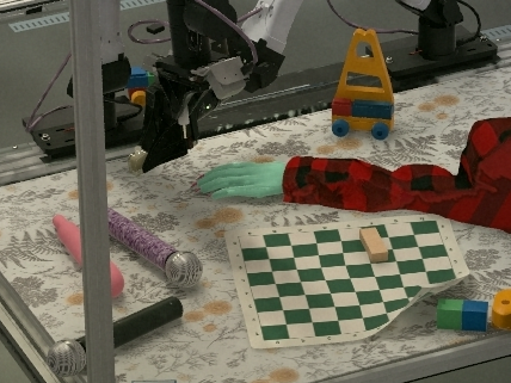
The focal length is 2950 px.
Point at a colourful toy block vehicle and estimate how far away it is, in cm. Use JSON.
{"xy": [357, 111], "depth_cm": 468.6}
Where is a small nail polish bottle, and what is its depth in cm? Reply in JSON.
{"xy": [134, 160], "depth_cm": 449.5}
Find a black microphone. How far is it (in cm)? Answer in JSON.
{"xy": [167, 313], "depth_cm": 421.1}
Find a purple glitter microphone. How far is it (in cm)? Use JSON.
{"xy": [184, 266], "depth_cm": 428.6}
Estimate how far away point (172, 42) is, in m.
4.32
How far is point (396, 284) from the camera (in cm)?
429.9
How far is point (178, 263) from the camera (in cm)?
429.0
